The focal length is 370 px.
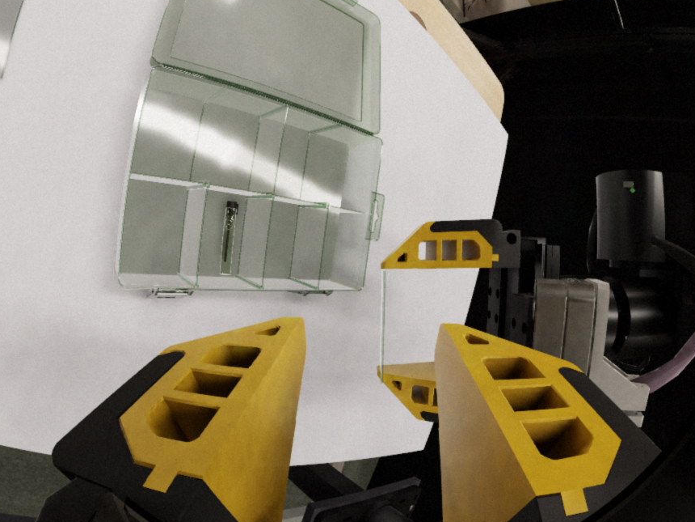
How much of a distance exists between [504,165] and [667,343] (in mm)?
1185

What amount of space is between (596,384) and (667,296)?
0.130m

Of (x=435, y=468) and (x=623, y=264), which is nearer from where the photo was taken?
(x=623, y=264)

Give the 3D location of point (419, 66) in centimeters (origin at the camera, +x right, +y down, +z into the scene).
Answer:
(8.1, -22.1, 38.0)

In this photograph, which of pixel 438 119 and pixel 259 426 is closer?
pixel 259 426

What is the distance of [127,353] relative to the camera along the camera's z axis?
0.221m

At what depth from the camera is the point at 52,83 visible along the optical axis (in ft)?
0.532

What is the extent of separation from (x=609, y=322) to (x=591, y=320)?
96 millimetres

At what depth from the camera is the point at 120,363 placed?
0.716 ft

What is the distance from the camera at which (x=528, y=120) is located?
1217mm

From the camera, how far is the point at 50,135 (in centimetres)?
16.9

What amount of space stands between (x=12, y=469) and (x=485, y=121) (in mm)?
1263

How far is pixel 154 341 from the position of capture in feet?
0.770

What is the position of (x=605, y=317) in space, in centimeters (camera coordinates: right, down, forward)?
(10.0, 2.1, 11.9)

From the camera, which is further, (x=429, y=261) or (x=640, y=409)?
(x=429, y=261)

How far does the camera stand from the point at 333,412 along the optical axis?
1.186ft

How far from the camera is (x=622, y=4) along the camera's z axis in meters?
0.808
